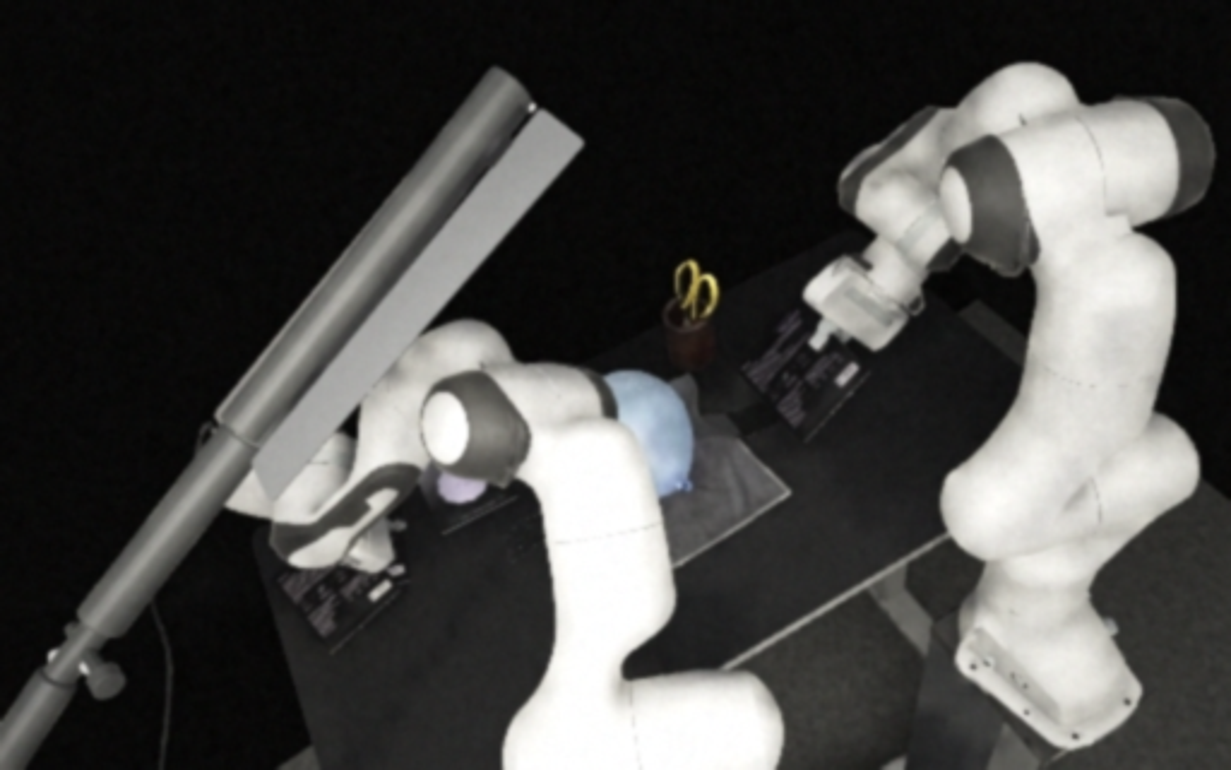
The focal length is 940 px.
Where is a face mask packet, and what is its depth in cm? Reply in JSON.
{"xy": [804, 371], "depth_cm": 134.4}
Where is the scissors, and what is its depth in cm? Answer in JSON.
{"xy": [696, 275], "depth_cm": 151.6}
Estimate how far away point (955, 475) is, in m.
0.955
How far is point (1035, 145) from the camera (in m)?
0.770
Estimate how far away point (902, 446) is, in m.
1.439
